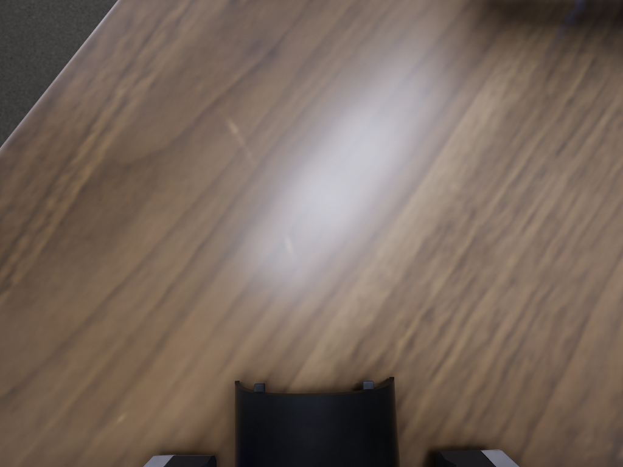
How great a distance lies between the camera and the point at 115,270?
8.0cm

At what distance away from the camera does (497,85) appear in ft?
0.28

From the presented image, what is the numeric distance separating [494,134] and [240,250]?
79mm

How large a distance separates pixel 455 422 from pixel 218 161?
0.309 ft

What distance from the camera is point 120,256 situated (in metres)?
0.08

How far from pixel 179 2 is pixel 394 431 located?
0.438ft

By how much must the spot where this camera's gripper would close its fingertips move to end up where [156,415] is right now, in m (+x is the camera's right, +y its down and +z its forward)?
(-0.044, -0.014, 0.003)

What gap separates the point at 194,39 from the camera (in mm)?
87

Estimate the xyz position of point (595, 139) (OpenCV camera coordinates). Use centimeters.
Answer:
(8.0, -2.6, 8.1)

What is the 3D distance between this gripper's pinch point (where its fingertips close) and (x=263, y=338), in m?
0.04

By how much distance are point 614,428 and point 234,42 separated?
146 mm

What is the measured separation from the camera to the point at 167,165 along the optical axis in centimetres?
8.3

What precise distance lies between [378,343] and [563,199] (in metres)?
0.07

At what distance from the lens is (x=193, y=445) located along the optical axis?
75mm

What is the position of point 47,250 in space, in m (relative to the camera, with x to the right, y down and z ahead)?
(-0.074, 0.005, 0.081)

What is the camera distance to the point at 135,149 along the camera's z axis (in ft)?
0.27

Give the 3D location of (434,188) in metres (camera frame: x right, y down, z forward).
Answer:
(0.034, -0.012, 0.081)

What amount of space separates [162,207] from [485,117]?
9.5cm

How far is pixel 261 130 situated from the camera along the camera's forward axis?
0.08 metres

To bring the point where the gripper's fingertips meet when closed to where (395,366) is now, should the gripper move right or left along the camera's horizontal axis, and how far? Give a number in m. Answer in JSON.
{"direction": "right", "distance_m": 0.018}

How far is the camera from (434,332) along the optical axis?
3.01 inches
